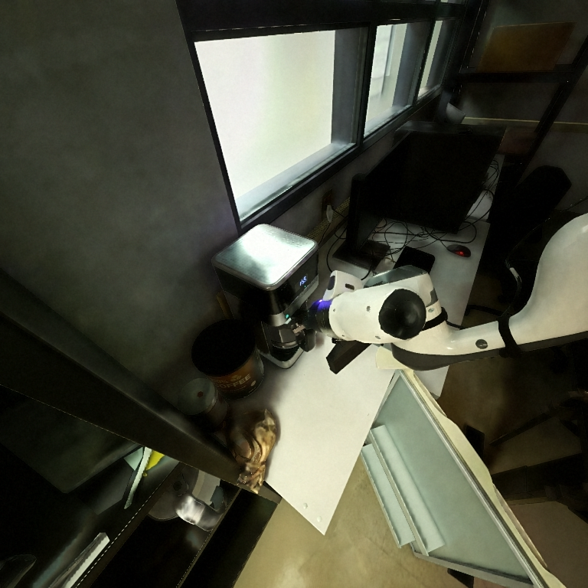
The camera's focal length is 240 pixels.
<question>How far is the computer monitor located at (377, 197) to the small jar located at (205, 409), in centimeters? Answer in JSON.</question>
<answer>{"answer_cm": 97.5}</answer>
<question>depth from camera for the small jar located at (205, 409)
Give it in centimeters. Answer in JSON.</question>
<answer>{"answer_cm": 54.9}</answer>
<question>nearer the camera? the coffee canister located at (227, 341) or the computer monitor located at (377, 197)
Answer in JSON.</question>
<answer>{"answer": "coffee canister"}</answer>
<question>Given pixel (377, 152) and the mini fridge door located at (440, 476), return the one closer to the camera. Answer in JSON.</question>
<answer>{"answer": "mini fridge door located at (440, 476)"}</answer>
